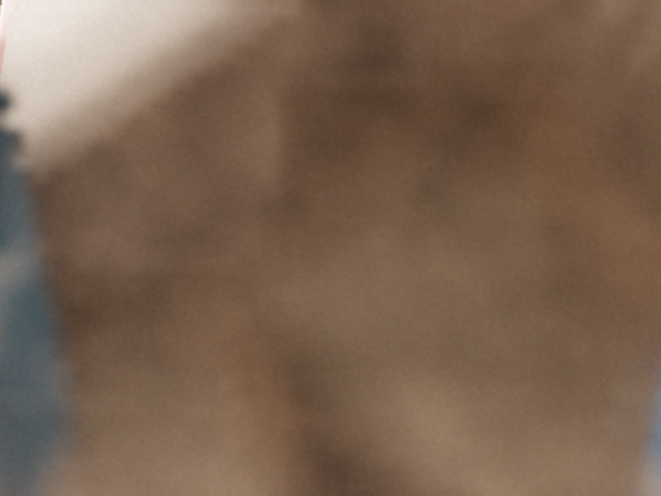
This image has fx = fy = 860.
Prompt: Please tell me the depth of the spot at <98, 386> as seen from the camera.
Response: 8.0 cm

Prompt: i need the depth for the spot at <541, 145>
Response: 8.5 cm

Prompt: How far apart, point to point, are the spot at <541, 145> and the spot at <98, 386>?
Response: 4.8 cm

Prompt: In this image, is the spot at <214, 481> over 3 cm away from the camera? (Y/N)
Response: Y

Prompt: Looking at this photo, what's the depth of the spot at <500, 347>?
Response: 7.9 cm

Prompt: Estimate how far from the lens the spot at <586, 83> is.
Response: 8.7 cm

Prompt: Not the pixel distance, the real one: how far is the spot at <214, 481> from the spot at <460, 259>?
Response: 3.0 cm

